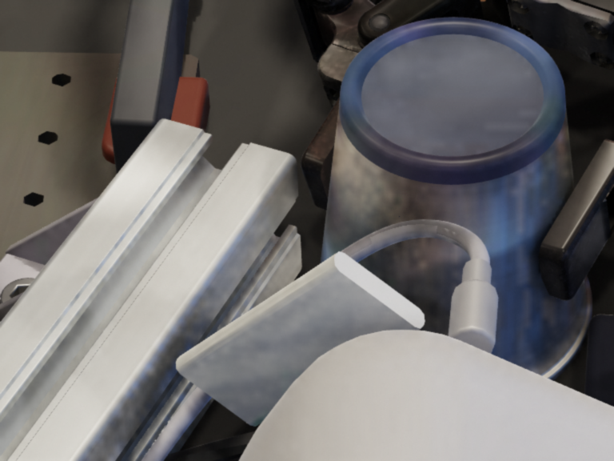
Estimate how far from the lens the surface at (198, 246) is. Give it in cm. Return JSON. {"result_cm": 55.9}
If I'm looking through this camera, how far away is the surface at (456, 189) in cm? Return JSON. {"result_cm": 54.2}
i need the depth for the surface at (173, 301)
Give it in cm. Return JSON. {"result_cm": 54.5}
